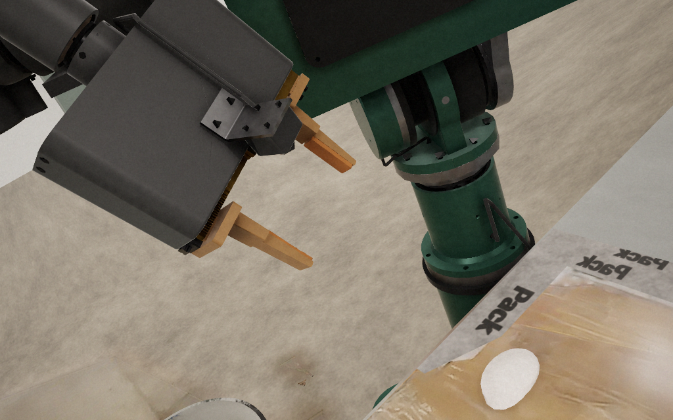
camera distance pixel x=487, y=186 minus pixel x=443, y=54 = 143 mm
pixel x=185, y=54 to pixel x=424, y=33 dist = 235 mm
estimated depth of pixel x=3, y=61 = 431 mm
